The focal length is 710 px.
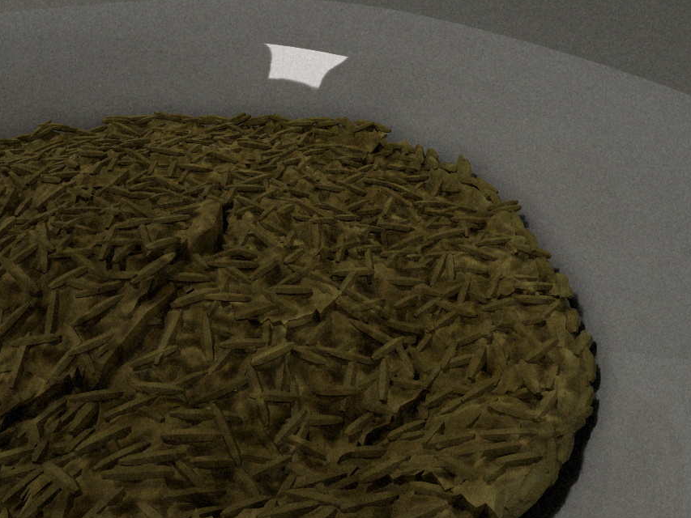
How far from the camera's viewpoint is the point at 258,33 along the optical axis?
18.8cm

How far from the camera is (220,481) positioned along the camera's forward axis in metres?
0.082

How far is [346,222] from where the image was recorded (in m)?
0.125

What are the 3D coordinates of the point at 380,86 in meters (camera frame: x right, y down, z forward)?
(0.008, -0.041, 0.170)

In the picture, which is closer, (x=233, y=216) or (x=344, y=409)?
(x=344, y=409)

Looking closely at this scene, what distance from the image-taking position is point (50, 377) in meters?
0.094

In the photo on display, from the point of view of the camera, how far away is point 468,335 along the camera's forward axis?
0.337 ft

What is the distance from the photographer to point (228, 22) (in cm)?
19.0

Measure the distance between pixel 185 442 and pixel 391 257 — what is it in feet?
0.161

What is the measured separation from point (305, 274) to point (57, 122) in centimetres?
10.0

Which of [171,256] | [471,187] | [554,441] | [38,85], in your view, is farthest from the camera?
[38,85]

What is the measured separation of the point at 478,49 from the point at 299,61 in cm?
4.7

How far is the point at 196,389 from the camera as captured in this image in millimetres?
93

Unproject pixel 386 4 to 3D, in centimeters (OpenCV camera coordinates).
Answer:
(2.1, -13.4, 37.3)

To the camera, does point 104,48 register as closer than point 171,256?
No

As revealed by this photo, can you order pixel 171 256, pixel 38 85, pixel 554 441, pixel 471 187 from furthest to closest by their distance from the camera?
pixel 38 85, pixel 471 187, pixel 171 256, pixel 554 441

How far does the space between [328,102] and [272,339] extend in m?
0.092

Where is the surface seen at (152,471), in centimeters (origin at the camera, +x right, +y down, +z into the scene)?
(-2.1, 2.3, 7.7)

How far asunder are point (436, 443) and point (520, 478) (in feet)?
0.041

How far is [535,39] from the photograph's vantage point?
1.019 ft

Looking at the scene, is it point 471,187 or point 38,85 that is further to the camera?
point 38,85

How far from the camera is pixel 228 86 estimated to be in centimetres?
18.4

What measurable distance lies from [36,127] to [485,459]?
14.2 cm
